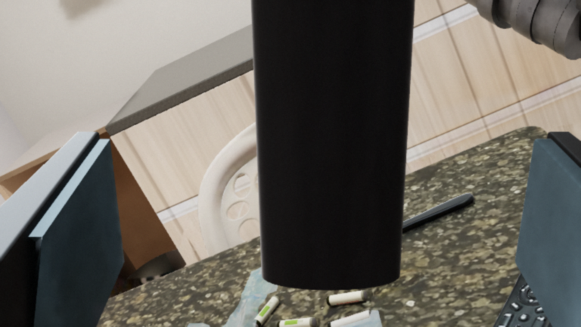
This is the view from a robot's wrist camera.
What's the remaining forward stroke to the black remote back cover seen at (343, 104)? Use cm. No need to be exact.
3 centimetres ahead.
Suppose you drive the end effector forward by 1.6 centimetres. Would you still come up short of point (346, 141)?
yes
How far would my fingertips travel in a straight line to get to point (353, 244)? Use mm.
Around 39 millimetres to point (353, 244).
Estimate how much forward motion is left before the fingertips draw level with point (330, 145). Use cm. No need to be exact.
About 3 centimetres.
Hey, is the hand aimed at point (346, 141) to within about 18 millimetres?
yes
